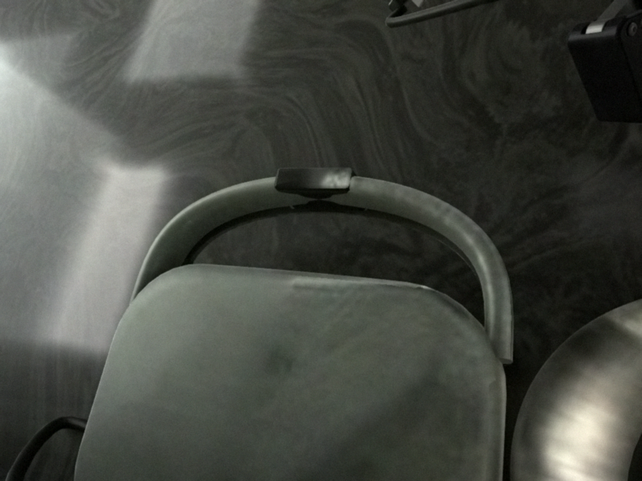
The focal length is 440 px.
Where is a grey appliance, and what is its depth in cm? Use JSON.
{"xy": [292, 347], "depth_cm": 21.4}
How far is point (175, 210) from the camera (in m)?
0.404
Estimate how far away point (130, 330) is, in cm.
25.6
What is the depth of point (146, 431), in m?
0.224
